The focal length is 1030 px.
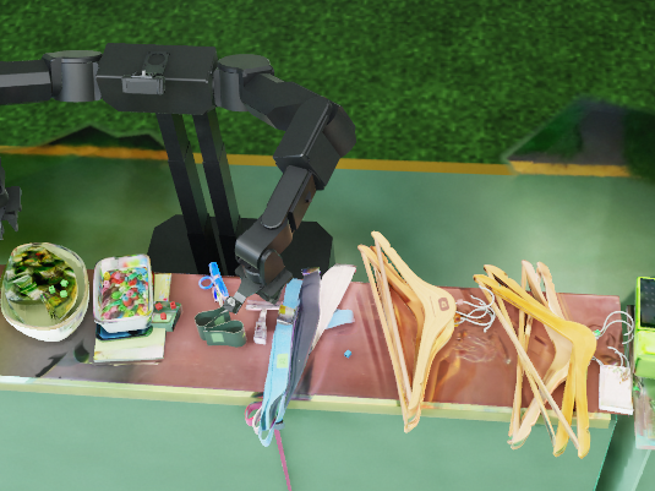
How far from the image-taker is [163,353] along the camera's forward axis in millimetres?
2202

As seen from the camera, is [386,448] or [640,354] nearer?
[640,354]

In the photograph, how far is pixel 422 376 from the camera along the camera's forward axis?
2.06 m

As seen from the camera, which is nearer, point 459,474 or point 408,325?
point 408,325

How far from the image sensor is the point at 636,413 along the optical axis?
2075mm

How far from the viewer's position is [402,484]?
2430 millimetres

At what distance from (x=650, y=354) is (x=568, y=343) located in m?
0.17

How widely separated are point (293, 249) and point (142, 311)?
1220 mm

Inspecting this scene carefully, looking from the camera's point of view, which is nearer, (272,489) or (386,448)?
(386,448)

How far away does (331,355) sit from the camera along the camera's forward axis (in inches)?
85.80

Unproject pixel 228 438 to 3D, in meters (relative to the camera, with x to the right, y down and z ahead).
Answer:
(-0.222, 0.434, 2.326)

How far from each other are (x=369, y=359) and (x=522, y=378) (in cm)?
32.0

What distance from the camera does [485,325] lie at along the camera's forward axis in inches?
84.87

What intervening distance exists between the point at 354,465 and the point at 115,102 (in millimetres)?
1009

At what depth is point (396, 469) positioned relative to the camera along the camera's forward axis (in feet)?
7.77

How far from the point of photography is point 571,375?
207.3 cm

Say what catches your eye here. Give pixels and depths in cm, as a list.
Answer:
- dark grey fabric belt (311, 281): 228.1 cm
- blue fabric belt (290, 300): 225.1 cm

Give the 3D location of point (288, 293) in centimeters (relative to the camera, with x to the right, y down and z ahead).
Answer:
(-8.6, 10.5, 226.9)
